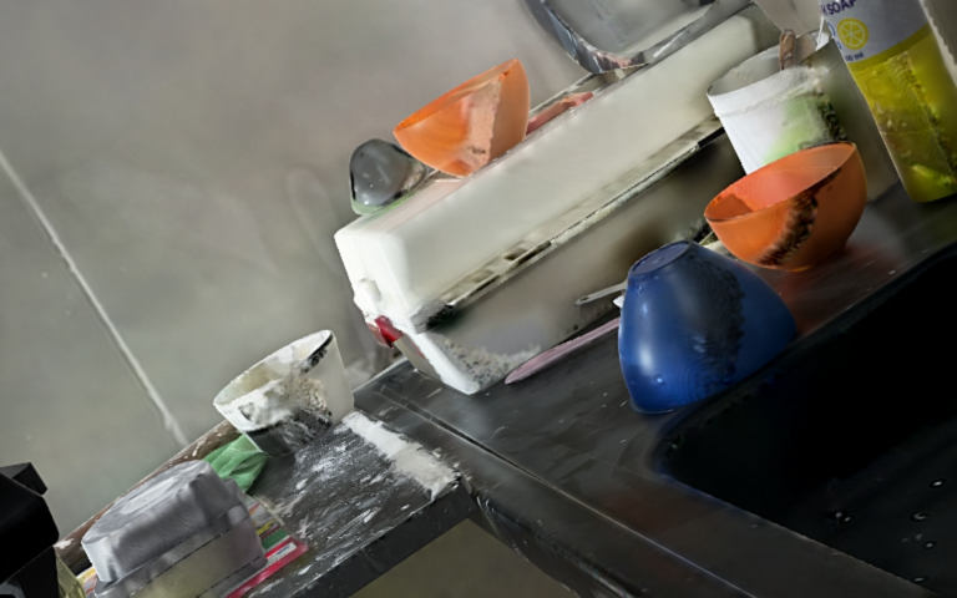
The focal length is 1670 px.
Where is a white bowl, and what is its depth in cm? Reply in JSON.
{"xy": [282, 424], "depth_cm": 138.9}
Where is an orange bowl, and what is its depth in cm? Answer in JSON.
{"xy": [815, 219], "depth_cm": 118.2}
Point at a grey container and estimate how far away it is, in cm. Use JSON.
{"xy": [158, 533], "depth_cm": 112.3}
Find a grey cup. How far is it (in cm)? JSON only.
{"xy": [369, 168], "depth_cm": 144.1}
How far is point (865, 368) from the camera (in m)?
1.10
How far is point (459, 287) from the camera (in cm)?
132.1
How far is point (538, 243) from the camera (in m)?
1.34
